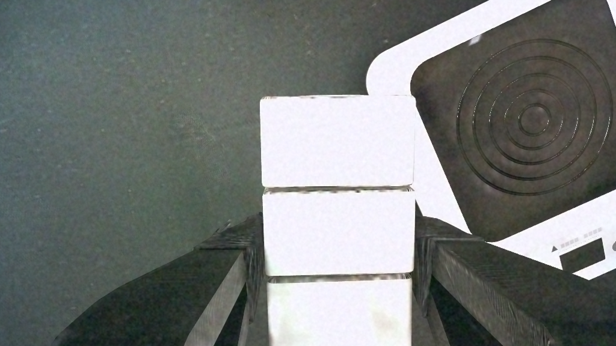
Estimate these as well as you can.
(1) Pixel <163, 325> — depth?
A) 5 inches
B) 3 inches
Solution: B) 3 inches
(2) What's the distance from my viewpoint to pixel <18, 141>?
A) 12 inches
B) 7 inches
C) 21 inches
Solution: A) 12 inches
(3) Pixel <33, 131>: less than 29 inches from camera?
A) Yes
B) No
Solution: A) Yes
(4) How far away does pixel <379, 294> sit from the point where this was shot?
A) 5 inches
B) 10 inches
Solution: A) 5 inches
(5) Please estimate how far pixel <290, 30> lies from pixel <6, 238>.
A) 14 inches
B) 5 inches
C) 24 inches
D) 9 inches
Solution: D) 9 inches
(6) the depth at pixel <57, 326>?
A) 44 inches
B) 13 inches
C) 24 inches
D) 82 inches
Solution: B) 13 inches
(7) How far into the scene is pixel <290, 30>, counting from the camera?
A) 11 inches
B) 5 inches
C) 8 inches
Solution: A) 11 inches
